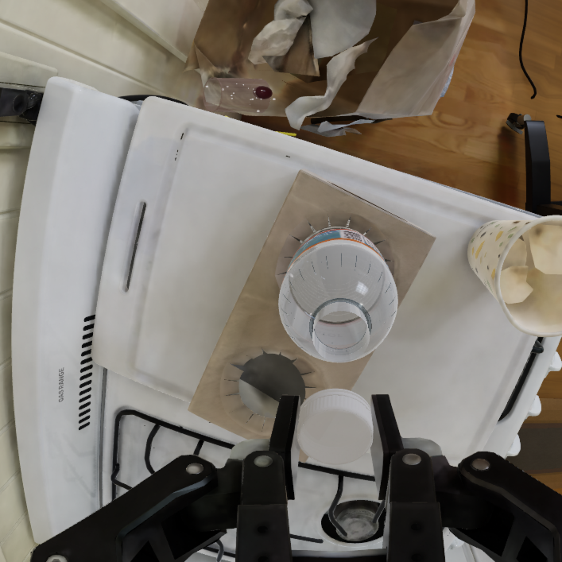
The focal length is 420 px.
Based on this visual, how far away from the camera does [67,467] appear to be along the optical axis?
1.500 feet

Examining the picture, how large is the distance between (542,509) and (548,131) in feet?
4.860

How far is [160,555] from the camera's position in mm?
94

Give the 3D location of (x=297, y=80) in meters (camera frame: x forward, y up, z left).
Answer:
(0.717, 0.369, -0.026)

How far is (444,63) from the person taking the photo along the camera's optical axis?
48.6 centimetres

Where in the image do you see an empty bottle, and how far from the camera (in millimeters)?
[335, 326], 277 millimeters

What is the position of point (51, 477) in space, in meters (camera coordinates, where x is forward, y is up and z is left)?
(0.430, -0.250, 0.280)

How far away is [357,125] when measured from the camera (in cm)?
122.4

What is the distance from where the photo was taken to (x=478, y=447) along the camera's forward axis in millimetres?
413

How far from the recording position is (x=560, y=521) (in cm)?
7.4

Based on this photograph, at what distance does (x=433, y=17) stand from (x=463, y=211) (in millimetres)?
534

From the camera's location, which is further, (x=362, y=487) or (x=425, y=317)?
(x=362, y=487)

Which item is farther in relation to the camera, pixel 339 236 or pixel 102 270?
pixel 102 270

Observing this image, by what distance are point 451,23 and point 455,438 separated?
47.8cm

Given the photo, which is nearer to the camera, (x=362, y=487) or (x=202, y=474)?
(x=202, y=474)

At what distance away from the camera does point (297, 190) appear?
0.284 meters

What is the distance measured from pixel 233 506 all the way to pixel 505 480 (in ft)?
0.239

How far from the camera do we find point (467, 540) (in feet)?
0.331
